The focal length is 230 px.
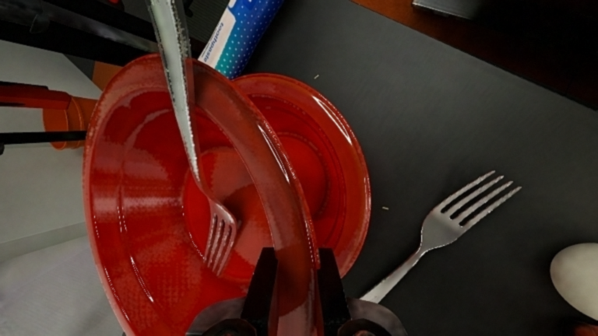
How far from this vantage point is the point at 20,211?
1038 mm

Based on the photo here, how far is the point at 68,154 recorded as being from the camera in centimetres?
143.7

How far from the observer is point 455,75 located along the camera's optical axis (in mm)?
157

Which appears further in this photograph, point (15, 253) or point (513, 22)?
point (15, 253)

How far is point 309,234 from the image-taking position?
0.073 metres

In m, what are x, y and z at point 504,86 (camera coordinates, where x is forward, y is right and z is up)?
(0.146, 0.130, 0.051)

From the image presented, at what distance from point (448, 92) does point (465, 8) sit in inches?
30.68

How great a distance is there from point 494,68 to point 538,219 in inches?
3.93

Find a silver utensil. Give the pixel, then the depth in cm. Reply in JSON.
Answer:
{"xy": [434, 222], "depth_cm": 17.1}

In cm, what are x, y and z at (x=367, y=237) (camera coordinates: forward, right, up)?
(19.7, 5.8, -5.9)

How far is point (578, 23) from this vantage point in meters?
0.593

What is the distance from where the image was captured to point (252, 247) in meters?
0.150

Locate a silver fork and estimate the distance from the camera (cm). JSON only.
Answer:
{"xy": [170, 26], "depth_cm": 7.0}

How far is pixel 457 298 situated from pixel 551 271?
6.1cm

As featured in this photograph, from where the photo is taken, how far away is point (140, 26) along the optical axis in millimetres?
355

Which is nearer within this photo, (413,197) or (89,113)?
(413,197)

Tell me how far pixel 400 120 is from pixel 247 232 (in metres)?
0.137

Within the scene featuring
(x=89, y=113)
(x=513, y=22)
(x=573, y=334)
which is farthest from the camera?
(x=89, y=113)

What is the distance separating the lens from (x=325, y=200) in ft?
0.683
